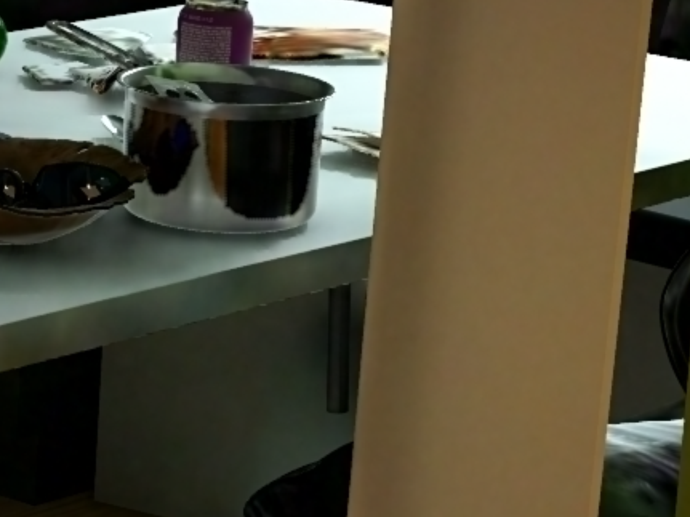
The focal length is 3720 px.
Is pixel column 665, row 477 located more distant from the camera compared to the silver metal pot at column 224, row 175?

no

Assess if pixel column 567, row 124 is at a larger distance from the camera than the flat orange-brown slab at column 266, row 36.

no

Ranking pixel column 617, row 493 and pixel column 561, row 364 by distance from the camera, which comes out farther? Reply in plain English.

That would be pixel column 617, row 493.

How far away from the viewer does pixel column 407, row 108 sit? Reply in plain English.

1.95 m or so.

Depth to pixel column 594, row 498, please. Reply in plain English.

It's roughly 1.92 m from the lens.

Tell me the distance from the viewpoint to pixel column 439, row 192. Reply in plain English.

About 1.94 m.

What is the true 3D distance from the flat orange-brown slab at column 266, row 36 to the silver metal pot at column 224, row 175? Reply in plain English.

About 0.82 m apart.

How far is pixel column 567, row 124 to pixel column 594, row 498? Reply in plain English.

Around 0.20 m, point to point.

